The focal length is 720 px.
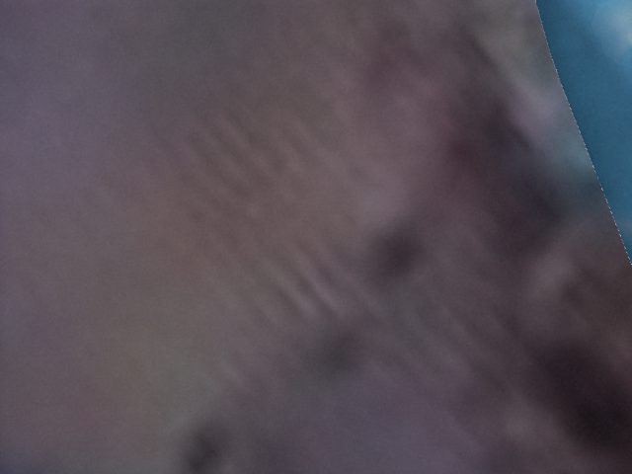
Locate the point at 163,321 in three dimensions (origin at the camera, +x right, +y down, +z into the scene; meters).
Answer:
(-0.015, 0.008, 0.069)

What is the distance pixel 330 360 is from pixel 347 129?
22 millimetres

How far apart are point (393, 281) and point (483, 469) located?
0.82 inches

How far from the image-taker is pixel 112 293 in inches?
2.70

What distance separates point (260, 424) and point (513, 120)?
0.125ft

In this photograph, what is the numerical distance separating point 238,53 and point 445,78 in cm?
2.0

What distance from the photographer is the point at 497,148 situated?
0.227ft

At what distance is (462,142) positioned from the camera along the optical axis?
0.227 feet

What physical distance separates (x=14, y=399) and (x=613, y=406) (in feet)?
0.19

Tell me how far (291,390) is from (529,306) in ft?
0.08

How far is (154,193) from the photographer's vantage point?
0.07m

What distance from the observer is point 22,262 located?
68 millimetres

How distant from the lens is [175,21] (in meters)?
0.07

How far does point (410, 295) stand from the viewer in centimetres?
7.0

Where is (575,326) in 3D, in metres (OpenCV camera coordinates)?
(0.025, 0.009, 0.071)

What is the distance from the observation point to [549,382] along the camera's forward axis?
0.07 m

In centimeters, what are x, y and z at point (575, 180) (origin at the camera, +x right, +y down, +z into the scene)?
(2.5, -0.5, 7.0)

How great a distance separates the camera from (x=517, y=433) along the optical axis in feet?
0.23
